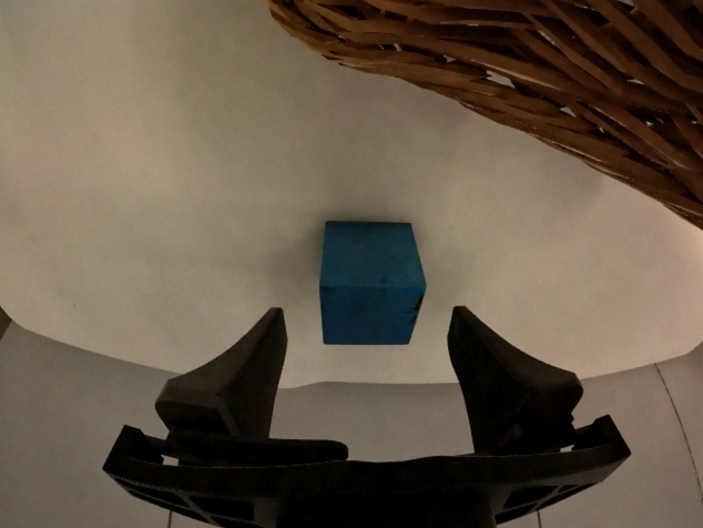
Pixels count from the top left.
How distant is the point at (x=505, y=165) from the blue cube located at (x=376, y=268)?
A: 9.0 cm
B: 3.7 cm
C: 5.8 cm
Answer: A
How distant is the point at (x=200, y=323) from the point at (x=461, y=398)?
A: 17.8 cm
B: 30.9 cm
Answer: B
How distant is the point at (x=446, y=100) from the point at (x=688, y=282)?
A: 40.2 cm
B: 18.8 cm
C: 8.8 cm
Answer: A
